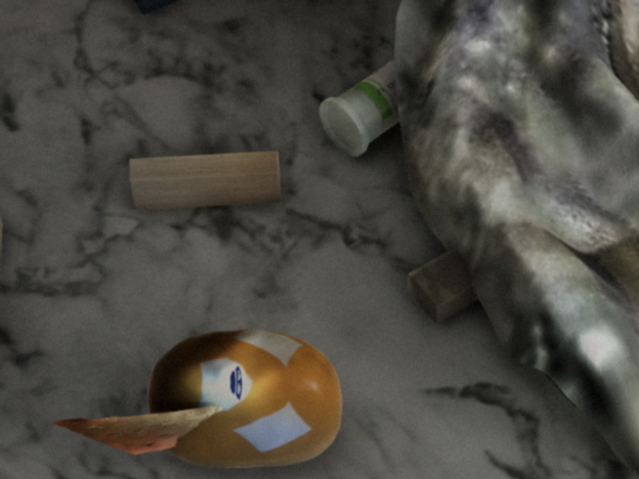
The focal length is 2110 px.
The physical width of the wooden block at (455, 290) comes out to 30 mm.
